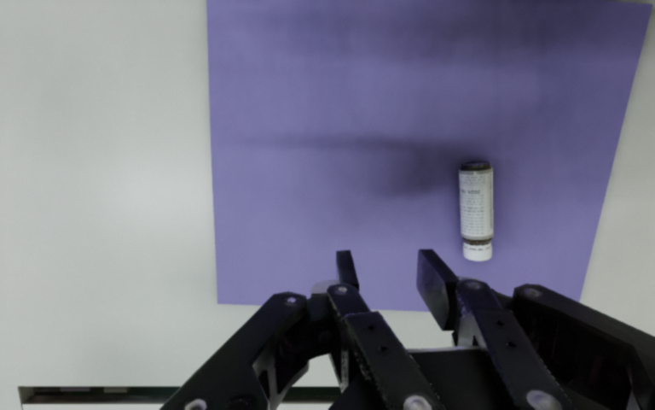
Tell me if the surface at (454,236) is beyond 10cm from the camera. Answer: Yes
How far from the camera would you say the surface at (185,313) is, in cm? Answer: Roughly 30.0cm
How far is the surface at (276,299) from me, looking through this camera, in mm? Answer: Roughly 118mm
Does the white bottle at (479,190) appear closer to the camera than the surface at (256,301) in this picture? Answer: Yes
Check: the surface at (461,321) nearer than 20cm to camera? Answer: Yes
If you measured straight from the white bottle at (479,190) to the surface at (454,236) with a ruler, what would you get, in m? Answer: Roughly 0.050m
